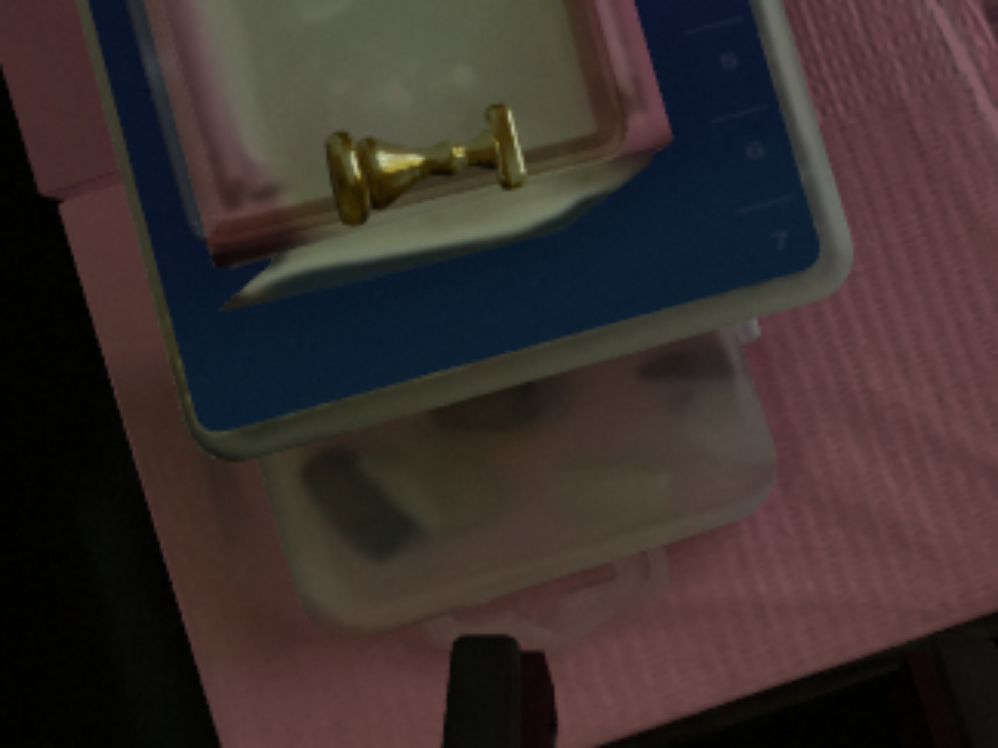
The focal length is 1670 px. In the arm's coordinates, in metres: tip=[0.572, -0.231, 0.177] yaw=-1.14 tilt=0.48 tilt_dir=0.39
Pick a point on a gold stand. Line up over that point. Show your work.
Gold stand: pixel (355, 189)
Where the gripper would land: (600, 506)
Error right in the picture ~ -0.036 m
Error up in the picture ~ 0.048 m
Picture right, in the arm's axes = (cos(yaw), sin(yaw)) = (cos(-1.14), sin(-1.14)) = (0.418, -0.909)
Picture up, in the arm's axes = (-sin(yaw), cos(yaw)) = (0.909, 0.418)
Move = error right * picture right + error up * picture up = -0.036 * (0.418, -0.909) + 0.048 * (0.909, 0.418) = (0.029, 0.053) m
Goal = tip + move = (0.572, -0.231) + (0.029, 0.053) = (0.601, -0.178) m
Distance to move = sqrt(0.029**2 + 0.053**2) = 0.060 m
Lined up before the move (within 0.02 m)? 0.060 >= 0.02, so no
